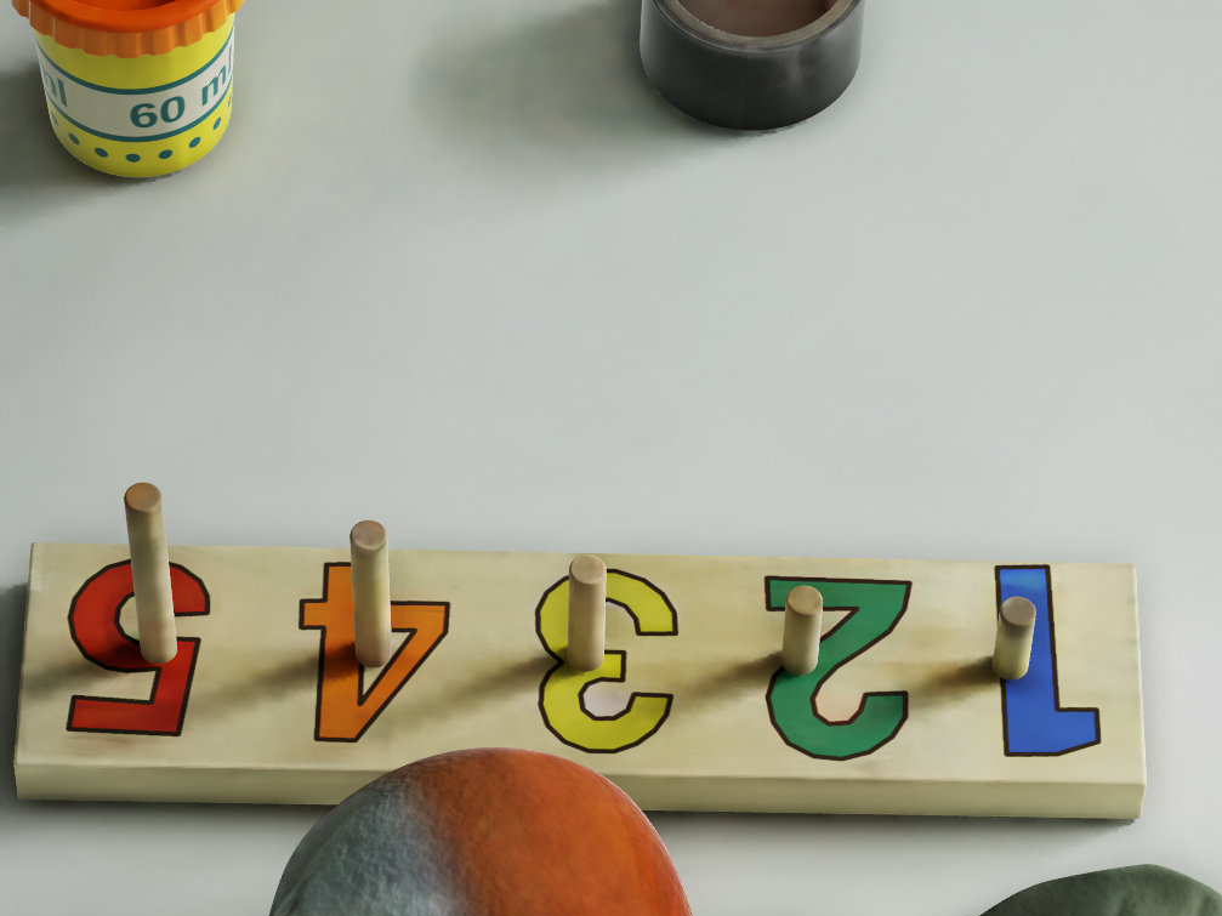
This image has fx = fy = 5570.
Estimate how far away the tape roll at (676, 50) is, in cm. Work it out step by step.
True size ≈ 4.4 cm
Edge pixels: (643, 65), (857, 65)
Size in the image = 857 − 643 = 214 px
Depth = focal length × true size ÷ size in the image = 5570 × 4.4 ÷ 214 = 114.5 cm
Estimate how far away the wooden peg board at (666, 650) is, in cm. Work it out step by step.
True size ≈ 21.3 cm
Edge pixels: (23, 639), (1140, 659)
Size in the image = √((1140 − 23)² + (659 − 639)²) = 1117 px
Depth = focal length × true size ÷ size in the image = 5570 × 21.3 ÷ 1117 = 106.2 cm
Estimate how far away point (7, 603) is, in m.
1.079
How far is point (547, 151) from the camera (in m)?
1.145
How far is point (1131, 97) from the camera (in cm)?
115.9
